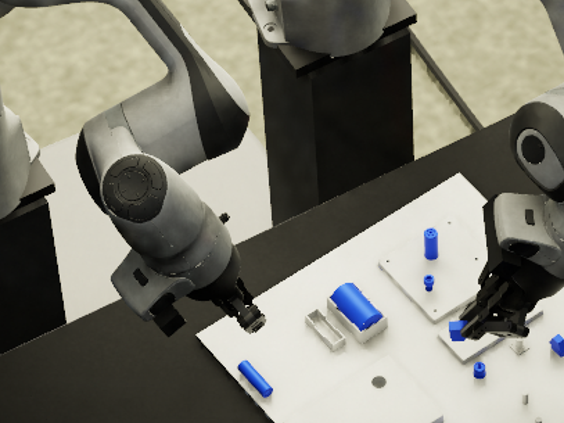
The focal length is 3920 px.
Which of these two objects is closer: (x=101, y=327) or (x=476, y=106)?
(x=101, y=327)

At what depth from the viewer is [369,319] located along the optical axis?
14.712 ft

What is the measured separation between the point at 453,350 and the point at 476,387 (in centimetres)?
5.4

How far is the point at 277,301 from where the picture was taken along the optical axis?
454.3 cm

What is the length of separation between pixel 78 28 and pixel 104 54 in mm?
67

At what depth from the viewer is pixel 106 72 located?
19.116 ft

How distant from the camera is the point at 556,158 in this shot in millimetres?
4172

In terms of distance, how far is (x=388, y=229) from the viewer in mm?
4599

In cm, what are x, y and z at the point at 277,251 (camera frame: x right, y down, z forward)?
(-0.5, 4.7, 459.6)

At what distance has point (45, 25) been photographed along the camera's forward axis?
5.89 meters

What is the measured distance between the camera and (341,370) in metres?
4.48

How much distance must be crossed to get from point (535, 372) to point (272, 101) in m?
0.65

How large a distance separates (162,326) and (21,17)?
1871 millimetres

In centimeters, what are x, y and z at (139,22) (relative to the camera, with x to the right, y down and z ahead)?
(-14.7, -19.4, 402.9)

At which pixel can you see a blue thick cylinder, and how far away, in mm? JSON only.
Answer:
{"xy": [347, 294], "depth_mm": 4503}

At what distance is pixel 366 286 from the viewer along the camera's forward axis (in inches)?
179.15
